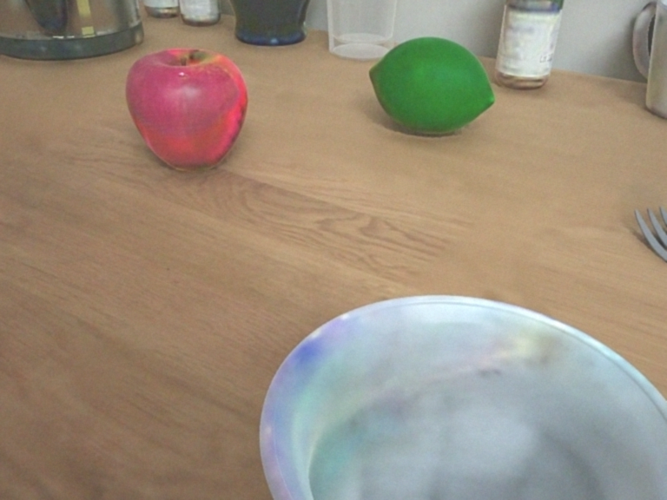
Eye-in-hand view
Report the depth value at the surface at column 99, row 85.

roughly 22 inches

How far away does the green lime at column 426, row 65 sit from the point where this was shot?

roughly 17 inches

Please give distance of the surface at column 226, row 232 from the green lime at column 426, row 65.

roughly 7 inches

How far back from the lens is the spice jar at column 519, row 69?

roughly 21 inches

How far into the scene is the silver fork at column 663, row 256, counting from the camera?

roughly 13 inches

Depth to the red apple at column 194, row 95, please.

roughly 14 inches

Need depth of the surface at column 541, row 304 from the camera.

roughly 11 inches

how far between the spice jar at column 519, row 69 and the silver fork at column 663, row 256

roughly 11 inches

